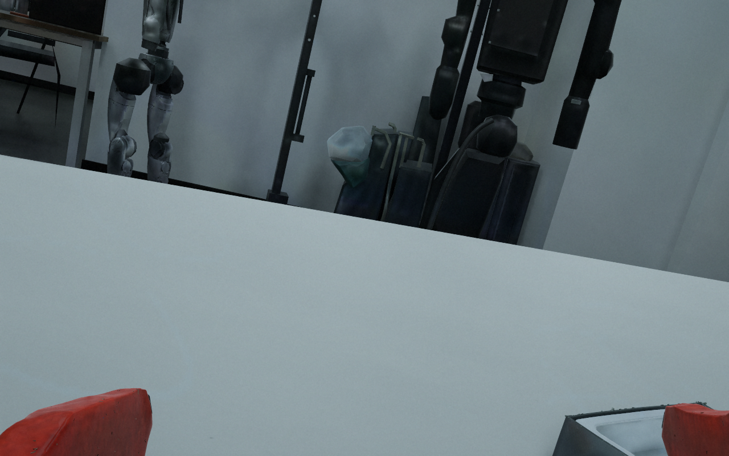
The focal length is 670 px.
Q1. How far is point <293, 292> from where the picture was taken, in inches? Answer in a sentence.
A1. It's roughly 17.0 inches from the lens.

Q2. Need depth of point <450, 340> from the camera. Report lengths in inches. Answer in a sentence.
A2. It's roughly 16.3 inches from the lens.

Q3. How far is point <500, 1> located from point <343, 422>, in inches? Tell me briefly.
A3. Around 71.1 inches, point to point.

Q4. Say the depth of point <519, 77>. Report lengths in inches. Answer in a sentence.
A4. It's roughly 76.8 inches from the lens.

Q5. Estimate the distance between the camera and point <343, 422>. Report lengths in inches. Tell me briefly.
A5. 11.3 inches from the camera.

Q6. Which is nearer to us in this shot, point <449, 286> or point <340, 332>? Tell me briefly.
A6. point <340, 332>

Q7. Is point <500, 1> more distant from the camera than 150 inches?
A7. no

